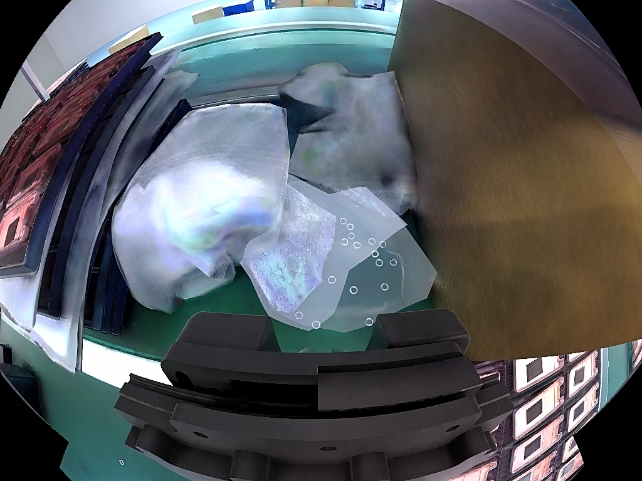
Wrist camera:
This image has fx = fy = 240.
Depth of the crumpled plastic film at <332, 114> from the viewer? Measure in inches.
10.4 in
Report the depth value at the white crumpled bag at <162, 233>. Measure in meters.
0.144 m
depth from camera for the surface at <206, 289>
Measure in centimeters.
22.6 cm
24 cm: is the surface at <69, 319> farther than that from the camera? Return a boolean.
false
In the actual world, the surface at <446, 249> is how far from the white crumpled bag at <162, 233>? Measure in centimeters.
23.1 cm
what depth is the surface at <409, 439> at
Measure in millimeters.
26 mm
